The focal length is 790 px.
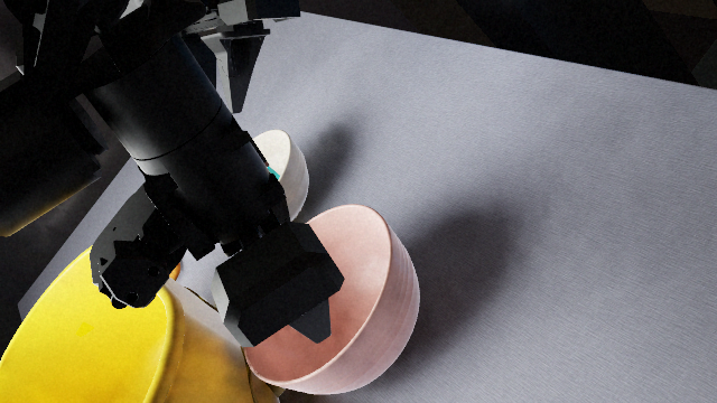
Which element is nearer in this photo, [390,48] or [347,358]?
[347,358]

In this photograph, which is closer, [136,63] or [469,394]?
[136,63]

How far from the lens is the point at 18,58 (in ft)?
1.216

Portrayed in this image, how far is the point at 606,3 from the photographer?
1017mm

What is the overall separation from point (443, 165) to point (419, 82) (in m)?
0.133

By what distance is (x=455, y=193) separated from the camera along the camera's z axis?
2.154 ft

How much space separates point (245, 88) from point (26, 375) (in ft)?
1.138

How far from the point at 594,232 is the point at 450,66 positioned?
0.284 meters

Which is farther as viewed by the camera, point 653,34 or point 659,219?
point 653,34

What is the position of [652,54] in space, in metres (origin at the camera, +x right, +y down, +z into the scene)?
(0.403, -0.202, 1.082)

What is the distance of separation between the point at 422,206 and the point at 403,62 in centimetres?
21.6

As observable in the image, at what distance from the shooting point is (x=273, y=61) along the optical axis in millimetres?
1062

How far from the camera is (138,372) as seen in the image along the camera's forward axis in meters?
0.820

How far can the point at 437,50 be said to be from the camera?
79.7cm

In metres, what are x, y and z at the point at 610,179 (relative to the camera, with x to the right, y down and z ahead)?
(0.176, -0.015, 0.552)

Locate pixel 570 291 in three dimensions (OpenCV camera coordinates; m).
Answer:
(0.140, 0.060, 0.522)

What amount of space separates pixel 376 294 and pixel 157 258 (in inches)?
10.23

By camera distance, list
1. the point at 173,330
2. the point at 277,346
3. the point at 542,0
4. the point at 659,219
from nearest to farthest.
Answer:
the point at 659,219
the point at 173,330
the point at 277,346
the point at 542,0

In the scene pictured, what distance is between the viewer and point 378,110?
31.96 inches

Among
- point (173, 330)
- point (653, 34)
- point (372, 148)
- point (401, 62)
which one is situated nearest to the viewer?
point (173, 330)

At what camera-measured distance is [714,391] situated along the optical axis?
1.385ft

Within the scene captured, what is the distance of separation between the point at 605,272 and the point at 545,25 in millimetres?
546

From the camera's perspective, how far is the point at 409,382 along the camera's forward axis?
0.575m
